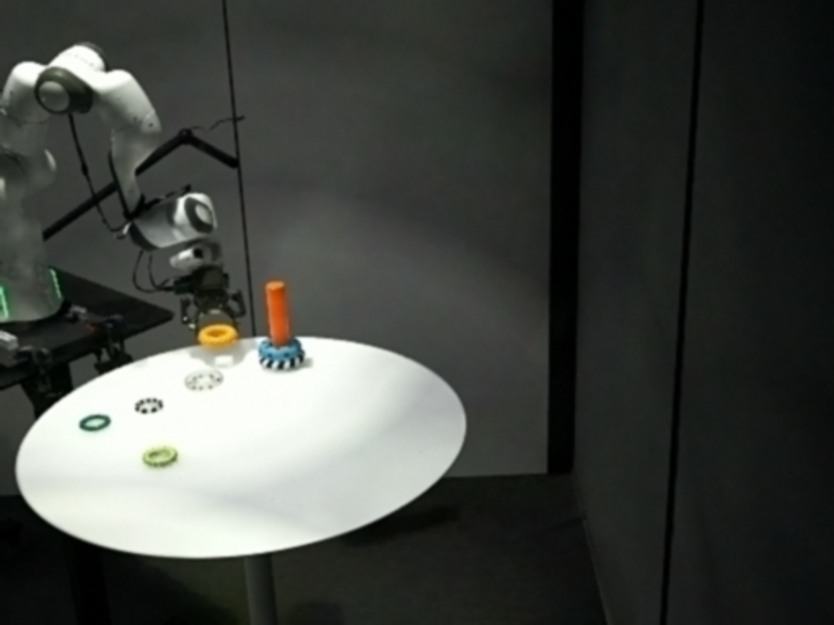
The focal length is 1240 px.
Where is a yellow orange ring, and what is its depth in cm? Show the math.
Location: (228, 334)
Opposite edges: (198, 336), (237, 336)
Apparent span = 237 - 198 = 39 px
Real span ≈ 8.7 cm
Depth = focal length * real span / apparent span = 1240 * 8.7 / 39 = 276.6 cm
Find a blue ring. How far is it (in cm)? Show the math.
Location: (266, 345)
Opposite edges: (259, 347), (301, 347)
Apparent span = 301 - 259 = 42 px
Real span ≈ 9.5 cm
Depth = focal length * real span / apparent span = 1240 * 9.5 / 42 = 280.5 cm
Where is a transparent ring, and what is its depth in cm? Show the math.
Location: (204, 373)
Opposite edges: (184, 380), (223, 380)
Apparent span = 223 - 184 = 39 px
Real span ≈ 8.4 cm
Depth = focal length * real span / apparent span = 1240 * 8.4 / 39 = 267.1 cm
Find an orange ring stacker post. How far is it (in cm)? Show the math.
Location: (274, 305)
Opposite edges: (275, 281), (281, 348)
Apparent span = sqrt((281 - 275)^2 + (348 - 281)^2) = 67 px
Real span ≈ 15.6 cm
Depth = focal length * real span / apparent span = 1240 * 15.6 / 67 = 288.7 cm
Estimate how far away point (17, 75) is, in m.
2.676
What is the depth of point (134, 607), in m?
3.760
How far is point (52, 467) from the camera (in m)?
2.437
